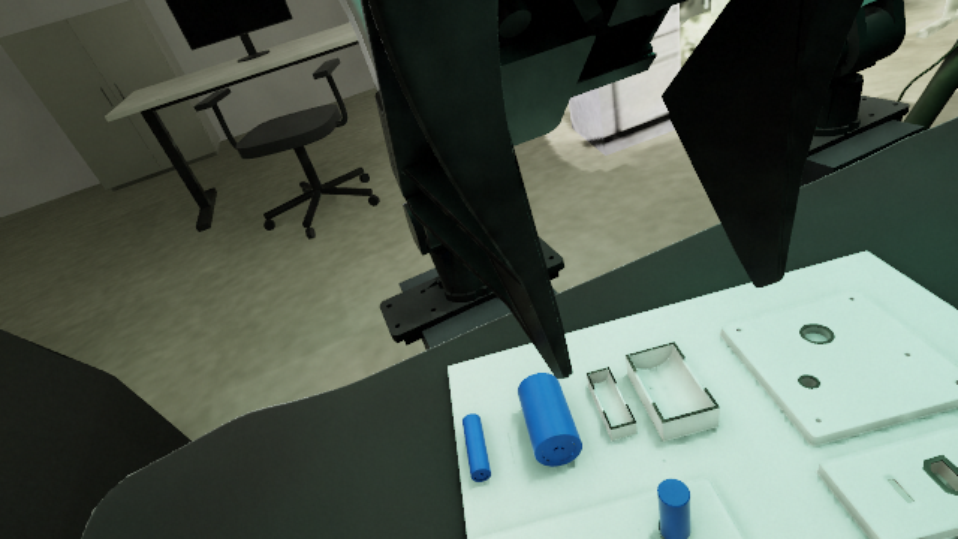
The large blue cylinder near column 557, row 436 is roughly 3.2cm across.
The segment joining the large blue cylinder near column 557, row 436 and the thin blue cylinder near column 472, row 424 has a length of 7.3cm.
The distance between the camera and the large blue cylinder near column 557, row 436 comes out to 32.9cm.
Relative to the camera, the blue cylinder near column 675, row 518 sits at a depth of 26.5cm.
